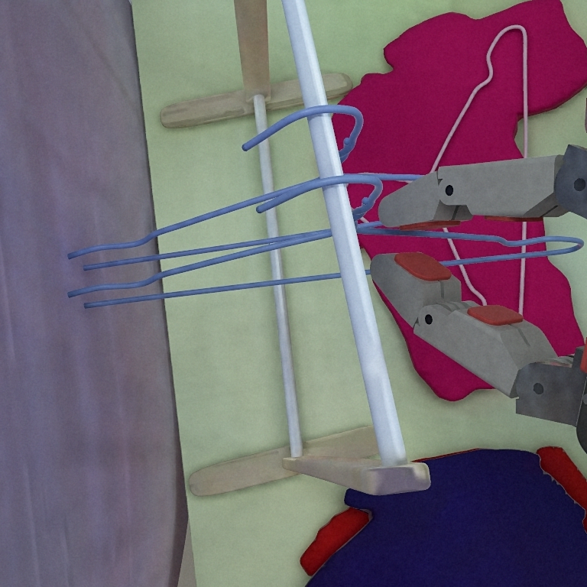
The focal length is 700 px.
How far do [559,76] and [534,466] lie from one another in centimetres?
44.5

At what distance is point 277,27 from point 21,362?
2.061ft

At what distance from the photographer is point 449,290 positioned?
0.419 m

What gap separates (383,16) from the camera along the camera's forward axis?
0.866 meters

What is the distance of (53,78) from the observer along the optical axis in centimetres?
54.4

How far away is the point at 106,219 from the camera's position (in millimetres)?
623

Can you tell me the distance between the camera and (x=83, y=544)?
0.423 metres

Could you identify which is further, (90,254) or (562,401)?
(90,254)

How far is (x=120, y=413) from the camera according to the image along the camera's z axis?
1.836ft

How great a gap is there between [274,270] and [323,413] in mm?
168

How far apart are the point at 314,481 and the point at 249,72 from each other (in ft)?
1.487

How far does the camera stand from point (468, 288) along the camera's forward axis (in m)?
0.768

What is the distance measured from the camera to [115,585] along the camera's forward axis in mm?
485

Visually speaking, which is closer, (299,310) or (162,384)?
(162,384)

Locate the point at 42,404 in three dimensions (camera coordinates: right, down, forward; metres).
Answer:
(-0.142, 0.063, 0.396)

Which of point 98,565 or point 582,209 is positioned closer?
point 582,209

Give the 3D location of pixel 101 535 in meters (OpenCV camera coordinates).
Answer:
(-0.127, 0.160, 0.463)
